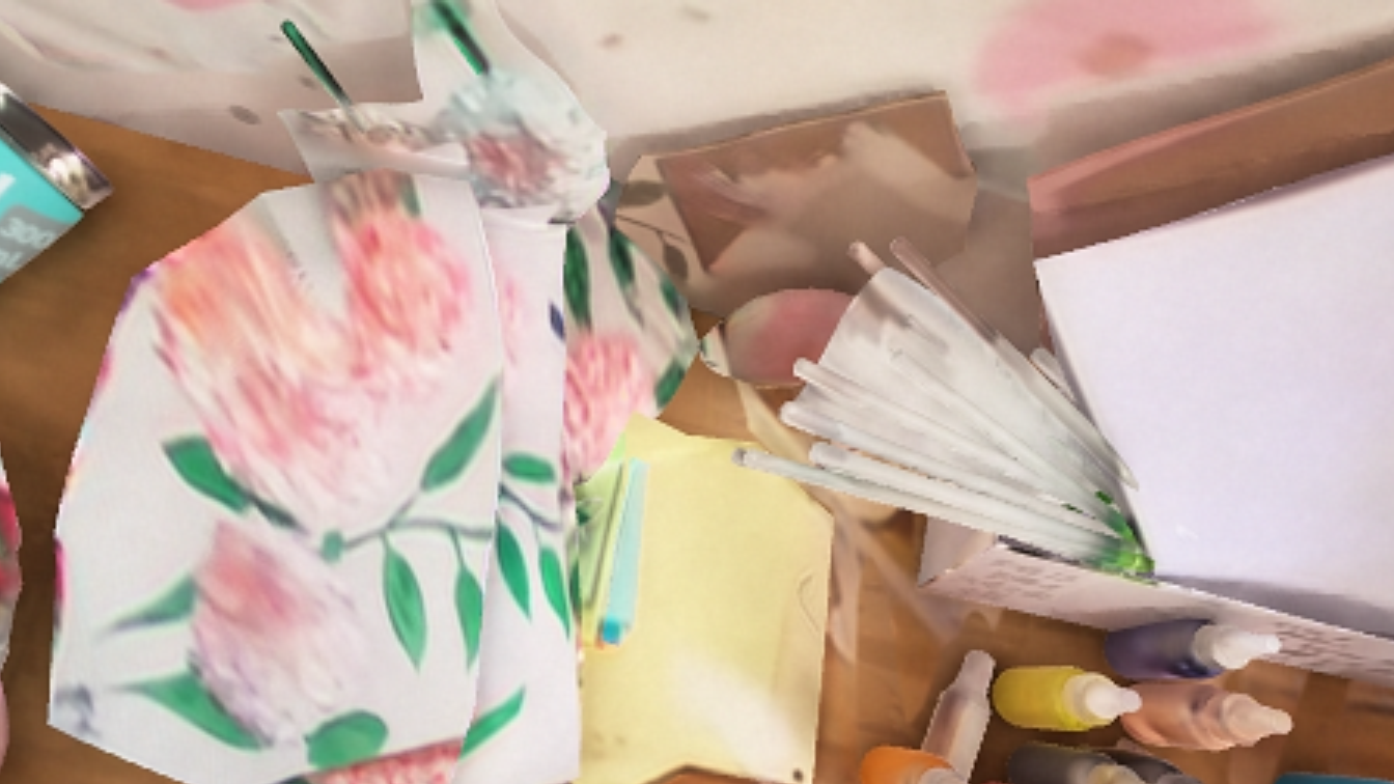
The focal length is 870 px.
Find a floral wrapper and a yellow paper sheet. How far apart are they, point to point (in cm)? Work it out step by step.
Floral wrapper: pixel (477, 116), depth ≈ 39.3 cm
Yellow paper sheet: pixel (751, 717), depth ≈ 47.0 cm
Gap in the image plane ≈ 32.3 cm
Depth gap = 47.0 − 39.3 = 7.7 cm
Total distance = √(gap in the image plane² + depth gap²) = √(32.3² + 7.7²) = 33.2 cm
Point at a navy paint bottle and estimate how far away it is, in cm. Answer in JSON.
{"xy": [1177, 654], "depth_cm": 44.8}
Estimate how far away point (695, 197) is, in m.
0.449
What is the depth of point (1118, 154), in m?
0.344
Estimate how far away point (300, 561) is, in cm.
41.7
